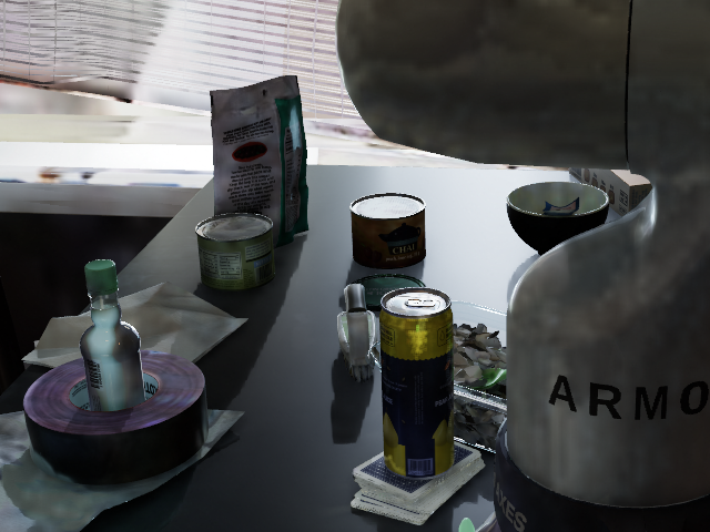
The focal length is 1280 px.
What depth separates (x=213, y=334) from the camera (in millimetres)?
1291

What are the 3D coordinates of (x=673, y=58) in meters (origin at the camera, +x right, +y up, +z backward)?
(0.119, 0.078, -0.476)

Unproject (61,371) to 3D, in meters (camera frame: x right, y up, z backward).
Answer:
(-0.260, -0.094, -1.131)

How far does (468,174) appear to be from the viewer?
173.6 cm

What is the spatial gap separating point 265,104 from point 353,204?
5.99 inches

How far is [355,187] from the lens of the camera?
5.593 ft

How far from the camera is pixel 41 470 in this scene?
1069mm

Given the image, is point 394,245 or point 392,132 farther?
point 394,245

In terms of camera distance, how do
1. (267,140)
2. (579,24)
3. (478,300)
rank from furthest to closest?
(267,140) → (478,300) → (579,24)

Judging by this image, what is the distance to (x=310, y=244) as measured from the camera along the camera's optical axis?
1.523 metres

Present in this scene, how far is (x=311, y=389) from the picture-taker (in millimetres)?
1185

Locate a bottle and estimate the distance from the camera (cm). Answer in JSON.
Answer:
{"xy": [118, 372], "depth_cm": 106.2}

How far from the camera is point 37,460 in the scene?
1.069 meters

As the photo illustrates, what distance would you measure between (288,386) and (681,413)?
0.686m

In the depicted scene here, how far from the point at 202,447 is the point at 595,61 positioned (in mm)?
688

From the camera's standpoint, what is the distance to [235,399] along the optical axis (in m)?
1.173

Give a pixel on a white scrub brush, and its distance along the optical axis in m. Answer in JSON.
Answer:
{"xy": [352, 333], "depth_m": 1.177}

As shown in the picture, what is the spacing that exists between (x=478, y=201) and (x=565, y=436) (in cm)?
109.5

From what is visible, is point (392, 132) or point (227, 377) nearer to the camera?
point (392, 132)
